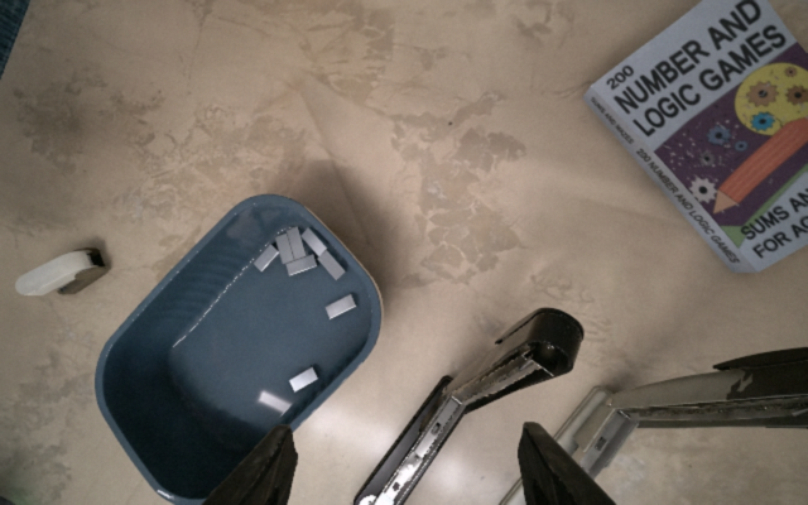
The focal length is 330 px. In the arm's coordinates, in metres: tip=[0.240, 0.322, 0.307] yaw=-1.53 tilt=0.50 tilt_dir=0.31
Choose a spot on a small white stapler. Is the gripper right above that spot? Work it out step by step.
Small white stapler: pixel (70, 269)
Where the gripper would land: (440, 331)
Gap right in the image ≈ -0.371 m
Gap up in the image ≈ 0.058 m
Image right, in the arm's axes = (cos(yaw), sin(yaw)) = (cos(-1.53), sin(-1.53)) = (0.041, -0.999)
Image up, in the arm's axes = (-sin(yaw), cos(yaw)) = (0.999, 0.041)
Move = gap right * image right + gap up * image up = -0.371 * (0.041, -0.999) + 0.058 * (0.999, 0.041) = (0.043, 0.373) m
Goal = tip + move = (0.240, 0.322) + (0.043, 0.373) = (0.283, 0.695) m
Distance to move = sqrt(0.043^2 + 0.373^2) = 0.375 m
Lined up (within 0.02 m)? 0.375 >= 0.02, so no
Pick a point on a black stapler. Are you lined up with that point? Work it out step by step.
Black stapler: pixel (514, 357)
Where the gripper would land: (440, 331)
Gap right in the image ≈ 0.046 m
Gap up in the image ≈ 0.003 m
Image right, in the arm's axes = (cos(yaw), sin(yaw)) = (cos(-1.53), sin(-1.53)) = (0.041, -0.999)
Image up, in the arm's axes = (-sin(yaw), cos(yaw)) = (0.999, 0.041)
Move = gap right * image right + gap up * image up = 0.046 * (0.041, -0.999) + 0.003 * (0.999, 0.041) = (0.005, -0.046) m
Goal = tip + move = (0.240, 0.322) + (0.005, -0.046) = (0.245, 0.276) m
Distance to move = sqrt(0.005^2 + (-0.046)^2) = 0.046 m
Lined up (within 0.02 m)? 0.046 >= 0.02, so no
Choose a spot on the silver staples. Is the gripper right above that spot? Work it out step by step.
Silver staples: pixel (298, 253)
Where the gripper would land: (440, 331)
Gap right in the image ≈ -0.136 m
Gap up in the image ≈ 0.073 m
Image right, in the arm's axes = (cos(yaw), sin(yaw)) = (cos(-1.53), sin(-1.53)) = (0.041, -0.999)
Image up, in the arm's axes = (-sin(yaw), cos(yaw)) = (0.999, 0.041)
Move = gap right * image right + gap up * image up = -0.136 * (0.041, -0.999) + 0.073 * (0.999, 0.041) = (0.067, 0.139) m
Goal = tip + move = (0.240, 0.322) + (0.067, 0.139) = (0.307, 0.461) m
Distance to move = sqrt(0.067^2 + 0.139^2) = 0.154 m
Lined up (within 0.02 m)? 0.154 >= 0.02, so no
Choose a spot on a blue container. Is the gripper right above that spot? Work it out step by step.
Blue container: pixel (227, 338)
Where the gripper would land: (440, 331)
Gap right in the image ≈ -0.213 m
Gap up in the image ≈ -0.012 m
Image right, in the arm's axes = (cos(yaw), sin(yaw)) = (cos(-1.53), sin(-1.53)) = (0.041, -0.999)
Image up, in the arm's axes = (-sin(yaw), cos(yaw)) = (0.999, 0.041)
Move = gap right * image right + gap up * image up = -0.213 * (0.041, -0.999) + (-0.012) * (0.999, 0.041) = (-0.021, 0.212) m
Goal = tip + move = (0.240, 0.322) + (-0.021, 0.212) = (0.219, 0.534) m
Distance to move = sqrt((-0.021)^2 + 0.212^2) = 0.213 m
Lined up (within 0.02 m)? 0.213 >= 0.02, so no
